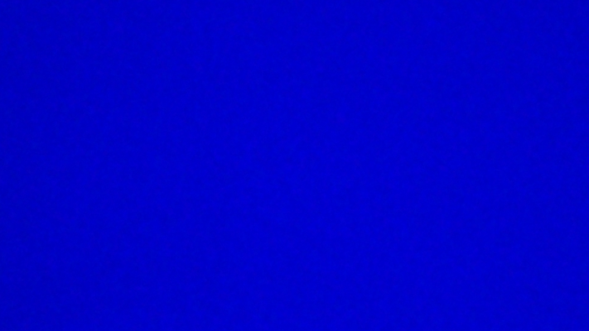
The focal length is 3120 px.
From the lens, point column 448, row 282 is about 32.3 inches away.
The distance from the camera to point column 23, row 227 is 32.3 inches.
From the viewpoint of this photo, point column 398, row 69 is 33.0 inches away.
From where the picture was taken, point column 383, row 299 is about 32.2 inches away.
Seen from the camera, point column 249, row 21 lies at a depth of 33.1 inches.
